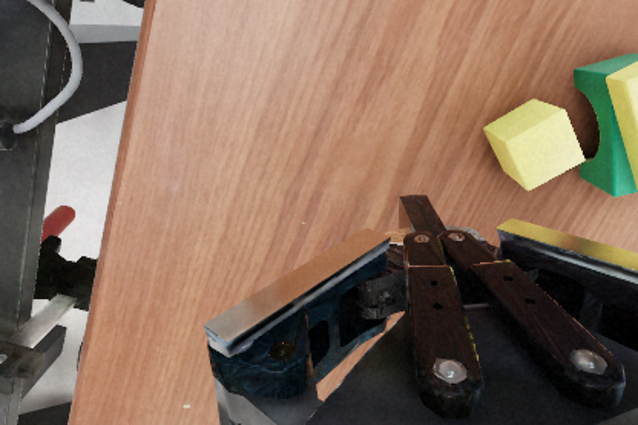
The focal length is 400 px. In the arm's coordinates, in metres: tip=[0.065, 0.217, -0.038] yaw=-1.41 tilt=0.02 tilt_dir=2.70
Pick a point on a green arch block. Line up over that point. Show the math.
Green arch block: pixel (608, 164)
Where the gripper would land: (395, 177)
Gap right in the picture ≈ 0.097 m
Gap up in the picture ≈ 0.010 m
Picture right, in the arm's axes = (cos(yaw), sin(yaw)) = (cos(-1.41), sin(-1.41)) = (0.160, -0.987)
Picture up, in the arm's axes = (-sin(yaw), cos(yaw)) = (0.987, 0.160)
Move = gap right · picture right + gap up · picture up = 0.097 · (0.160, -0.987) + 0.010 · (0.987, 0.160) = (0.025, -0.094) m
New position = tip + move = (0.065, 0.217) + (0.025, -0.094) = (0.090, 0.123) m
Distance to move = √(0.025² + (-0.094)²) = 0.097 m
Lined up already (within 0.02 m)? 0.097 ≥ 0.02, so no
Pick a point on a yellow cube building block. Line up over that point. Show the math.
Yellow cube building block: pixel (536, 143)
Where the gripper would land: (395, 177)
Gap right in the picture ≈ 0.060 m
Gap up in the picture ≈ 0.024 m
Picture right, in the arm's axes = (cos(yaw), sin(yaw)) = (cos(-1.41), sin(-1.41)) = (0.160, -0.987)
Picture up, in the arm's axes = (-sin(yaw), cos(yaw)) = (0.987, 0.160)
Move = gap right · picture right + gap up · picture up = 0.060 · (0.160, -0.987) + 0.024 · (0.987, 0.160) = (0.033, -0.055) m
New position = tip + move = (0.065, 0.217) + (0.033, -0.055) = (0.098, 0.162) m
Distance to move = √(0.033² + (-0.055)²) = 0.064 m
Lined up already (within 0.02 m)? 0.064 ≥ 0.02, so no
